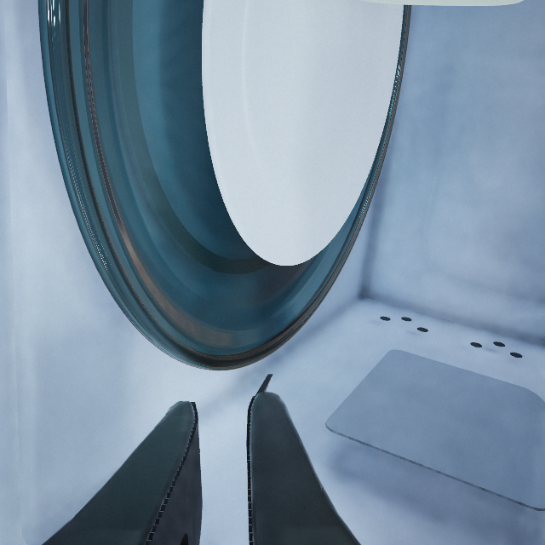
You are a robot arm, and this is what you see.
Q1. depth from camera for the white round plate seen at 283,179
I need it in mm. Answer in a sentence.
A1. The estimated depth of the white round plate seen at 283,179 from the camera is 209 mm.

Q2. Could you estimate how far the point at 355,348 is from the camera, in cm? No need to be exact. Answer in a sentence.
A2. Relative to the camera, the point at 355,348 sits at a depth of 30 cm.

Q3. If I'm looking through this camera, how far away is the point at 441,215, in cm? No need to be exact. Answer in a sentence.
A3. The point at 441,215 has a depth from the camera of 34 cm.

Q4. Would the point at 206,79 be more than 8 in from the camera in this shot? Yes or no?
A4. no

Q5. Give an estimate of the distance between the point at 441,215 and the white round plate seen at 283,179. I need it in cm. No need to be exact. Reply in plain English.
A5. Straight-line distance, the point at 441,215 to the white round plate seen at 283,179: 17 cm.

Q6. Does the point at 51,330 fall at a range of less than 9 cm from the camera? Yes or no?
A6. no

